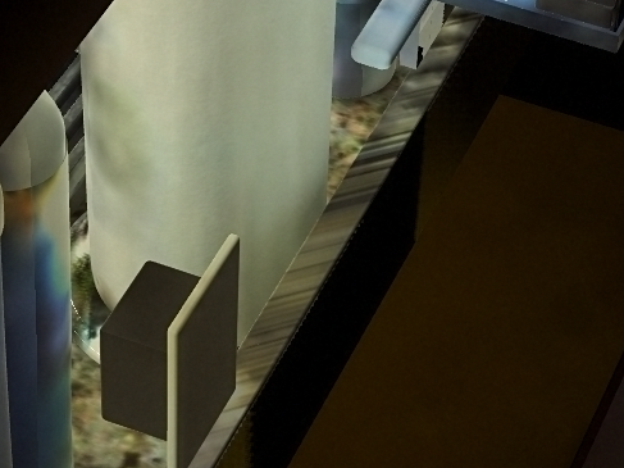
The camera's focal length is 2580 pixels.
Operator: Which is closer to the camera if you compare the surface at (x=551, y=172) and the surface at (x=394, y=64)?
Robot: The surface at (x=394, y=64).
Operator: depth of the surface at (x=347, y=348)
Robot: 1.52 m.
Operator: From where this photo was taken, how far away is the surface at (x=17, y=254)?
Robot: 1.25 m.
